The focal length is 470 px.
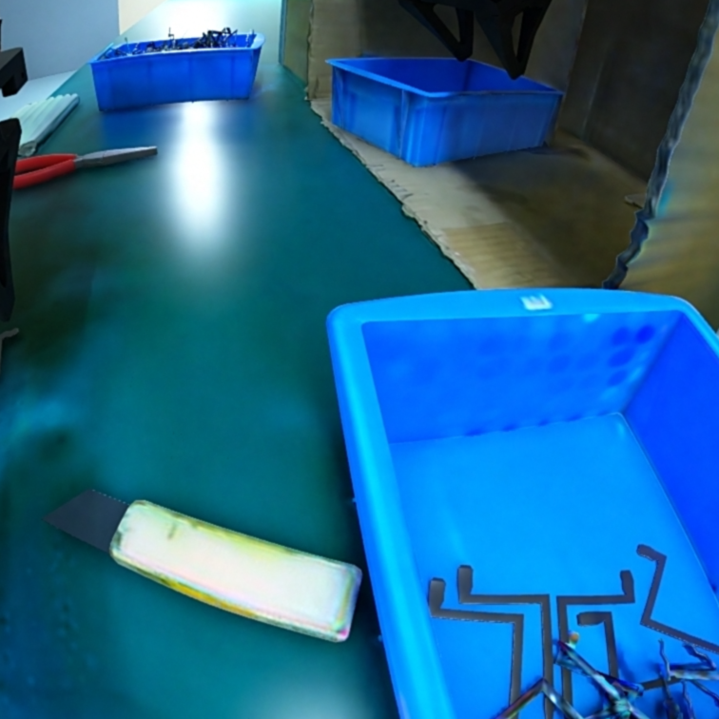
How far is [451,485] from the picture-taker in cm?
15.4

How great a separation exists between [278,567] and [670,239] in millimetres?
173

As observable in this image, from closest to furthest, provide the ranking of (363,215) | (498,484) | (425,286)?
(498,484) < (425,286) < (363,215)

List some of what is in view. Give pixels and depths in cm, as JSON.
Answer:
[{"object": "yellow utility knife", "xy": [285, 603], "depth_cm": 12.2}, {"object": "empty blue bin", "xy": [418, 126], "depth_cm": 31.6}]

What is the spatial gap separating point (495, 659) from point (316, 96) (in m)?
0.526

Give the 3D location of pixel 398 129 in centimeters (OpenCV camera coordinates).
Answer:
(2.9, -17.7, 33.5)

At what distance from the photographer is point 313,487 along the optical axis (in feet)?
0.518

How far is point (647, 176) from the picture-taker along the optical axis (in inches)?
15.54

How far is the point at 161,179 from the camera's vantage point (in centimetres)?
31.3

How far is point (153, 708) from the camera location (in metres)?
0.100

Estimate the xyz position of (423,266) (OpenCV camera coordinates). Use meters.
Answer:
(0.035, -0.051, 0.254)

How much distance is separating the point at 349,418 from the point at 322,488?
65 millimetres

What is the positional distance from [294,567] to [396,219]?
0.731 ft

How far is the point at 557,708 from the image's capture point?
9.9 cm

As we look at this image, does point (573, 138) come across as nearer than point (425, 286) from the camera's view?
No

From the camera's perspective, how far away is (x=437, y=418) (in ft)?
0.523

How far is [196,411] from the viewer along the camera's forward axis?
0.576ft

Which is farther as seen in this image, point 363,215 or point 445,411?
point 363,215
